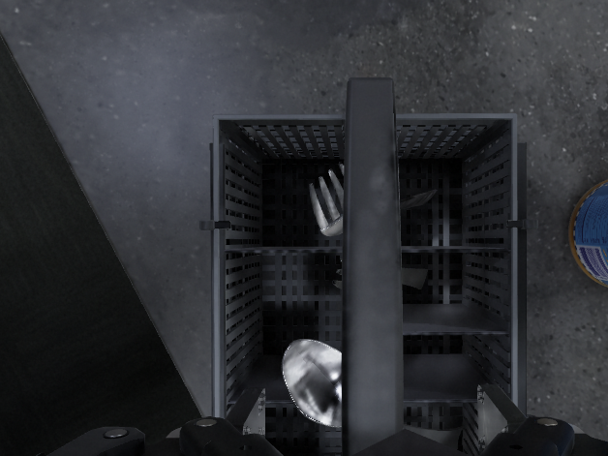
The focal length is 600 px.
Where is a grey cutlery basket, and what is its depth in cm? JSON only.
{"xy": [375, 304], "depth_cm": 19.4}
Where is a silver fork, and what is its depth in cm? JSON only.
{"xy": [337, 224], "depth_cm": 26.1}
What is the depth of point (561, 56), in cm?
40.9
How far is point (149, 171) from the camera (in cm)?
40.7
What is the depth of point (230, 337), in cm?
31.2
